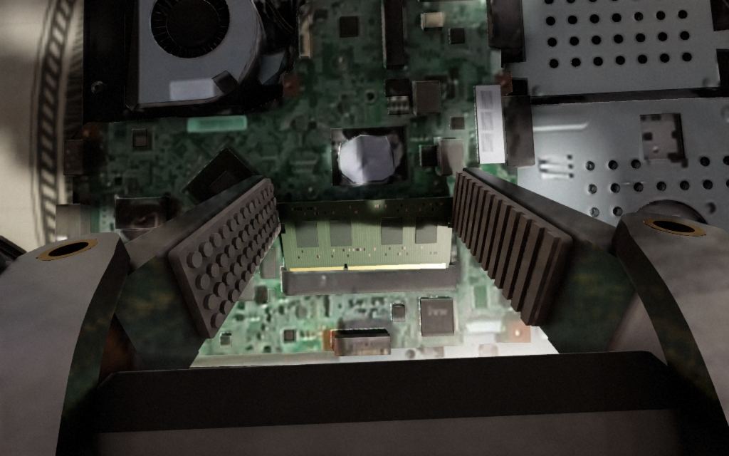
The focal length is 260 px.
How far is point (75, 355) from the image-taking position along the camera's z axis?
0.068ft

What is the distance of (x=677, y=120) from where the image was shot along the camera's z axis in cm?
11.8

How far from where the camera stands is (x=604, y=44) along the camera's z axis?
0.120m

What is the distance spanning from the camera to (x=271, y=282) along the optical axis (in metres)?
0.109

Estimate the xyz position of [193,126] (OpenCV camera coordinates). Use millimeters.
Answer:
(-74, -44, 113)

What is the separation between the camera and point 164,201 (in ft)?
0.360

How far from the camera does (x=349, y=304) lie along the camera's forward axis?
10.9 cm

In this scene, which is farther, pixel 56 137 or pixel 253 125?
pixel 56 137

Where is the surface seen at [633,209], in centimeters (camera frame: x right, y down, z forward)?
(11.8, -0.8, 11.4)

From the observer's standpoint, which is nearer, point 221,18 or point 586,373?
point 586,373

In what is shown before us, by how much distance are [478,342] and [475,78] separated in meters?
0.113

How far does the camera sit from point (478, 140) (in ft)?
0.363

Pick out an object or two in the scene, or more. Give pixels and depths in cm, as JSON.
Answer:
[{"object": "green memory stick", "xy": [329, 238], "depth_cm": 10.3}]

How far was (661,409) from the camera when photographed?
0.065ft

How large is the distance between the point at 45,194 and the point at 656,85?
0.303 meters

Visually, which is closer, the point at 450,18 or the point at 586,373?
the point at 586,373

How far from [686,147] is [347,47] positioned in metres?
0.159

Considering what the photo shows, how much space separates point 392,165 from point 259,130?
0.197 ft
